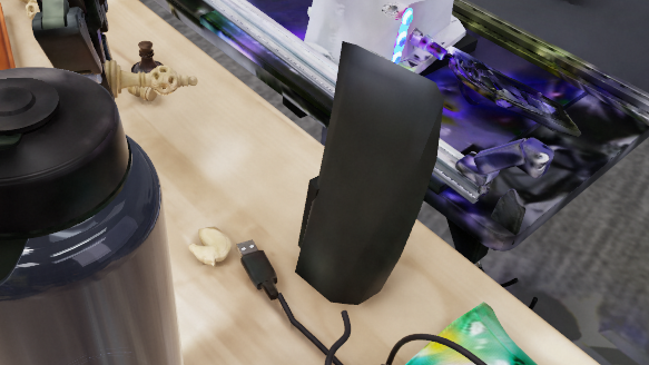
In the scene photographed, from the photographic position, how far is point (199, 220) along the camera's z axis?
483mm

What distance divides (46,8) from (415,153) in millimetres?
233

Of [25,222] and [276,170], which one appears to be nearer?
[25,222]

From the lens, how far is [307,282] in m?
0.450

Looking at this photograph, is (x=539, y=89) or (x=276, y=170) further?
(x=539, y=89)

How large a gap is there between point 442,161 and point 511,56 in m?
0.292

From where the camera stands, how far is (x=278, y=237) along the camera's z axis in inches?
18.81

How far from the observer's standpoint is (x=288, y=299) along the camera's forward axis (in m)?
0.439

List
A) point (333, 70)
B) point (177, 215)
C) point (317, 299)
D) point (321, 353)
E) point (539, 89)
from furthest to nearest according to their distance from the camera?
1. point (539, 89)
2. point (333, 70)
3. point (177, 215)
4. point (317, 299)
5. point (321, 353)

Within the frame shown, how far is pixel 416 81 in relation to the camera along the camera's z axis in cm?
34.1

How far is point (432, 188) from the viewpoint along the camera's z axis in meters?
0.720

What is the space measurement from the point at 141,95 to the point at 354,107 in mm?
266

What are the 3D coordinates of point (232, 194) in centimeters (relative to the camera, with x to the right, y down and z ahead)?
(-6.9, 0.9, 50.5)

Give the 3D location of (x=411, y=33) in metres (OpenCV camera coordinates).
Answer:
(0.105, -0.179, 0.817)

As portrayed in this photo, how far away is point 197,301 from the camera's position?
0.433 meters

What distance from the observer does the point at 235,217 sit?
19.22 inches

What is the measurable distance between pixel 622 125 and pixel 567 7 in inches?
11.53

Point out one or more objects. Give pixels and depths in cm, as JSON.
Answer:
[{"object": "tall black slab", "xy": [345, 240], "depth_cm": 41.1}]
